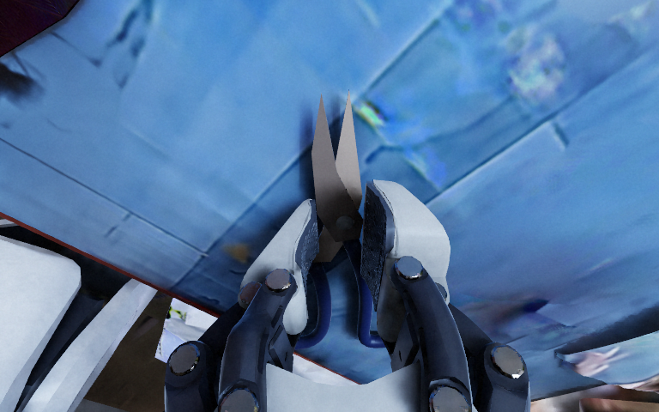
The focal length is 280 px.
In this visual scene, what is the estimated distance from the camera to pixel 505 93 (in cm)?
10.7

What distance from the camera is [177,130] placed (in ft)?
0.384

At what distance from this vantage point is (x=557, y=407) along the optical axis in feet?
0.852

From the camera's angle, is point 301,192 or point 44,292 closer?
point 301,192

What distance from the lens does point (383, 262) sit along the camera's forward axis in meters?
0.093

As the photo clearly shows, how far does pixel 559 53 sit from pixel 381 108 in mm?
63

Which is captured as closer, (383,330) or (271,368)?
(271,368)

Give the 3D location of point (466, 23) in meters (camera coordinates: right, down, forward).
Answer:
(0.046, -0.061, 0.094)

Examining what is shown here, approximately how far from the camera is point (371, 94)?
10.8 cm

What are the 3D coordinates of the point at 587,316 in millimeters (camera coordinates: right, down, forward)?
(172, 73, 187)

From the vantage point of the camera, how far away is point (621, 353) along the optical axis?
19.1 centimetres

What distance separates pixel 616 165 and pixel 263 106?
15.4 centimetres

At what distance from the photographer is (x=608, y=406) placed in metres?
0.226

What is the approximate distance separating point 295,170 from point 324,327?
107 millimetres

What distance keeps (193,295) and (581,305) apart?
9.83 inches

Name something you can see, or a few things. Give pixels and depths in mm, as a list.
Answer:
- blue handled scissors (335, 207): 128 mm

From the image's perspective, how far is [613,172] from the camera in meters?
0.125

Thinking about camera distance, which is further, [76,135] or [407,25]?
[76,135]
